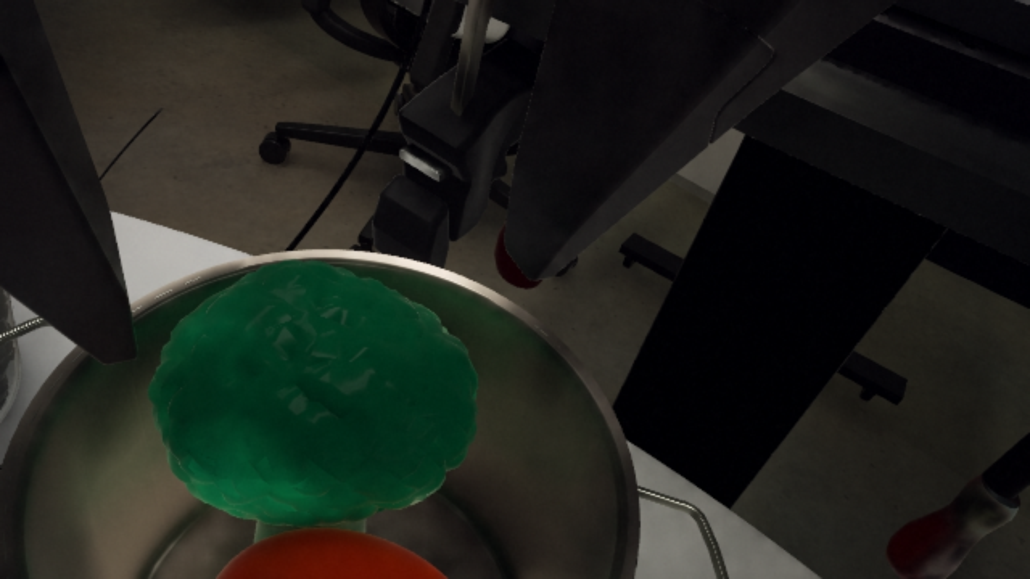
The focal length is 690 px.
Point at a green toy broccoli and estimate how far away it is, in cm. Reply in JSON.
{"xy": [358, 427], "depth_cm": 10.5}
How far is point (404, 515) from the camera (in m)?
0.173
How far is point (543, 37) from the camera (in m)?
0.191
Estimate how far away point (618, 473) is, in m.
0.115
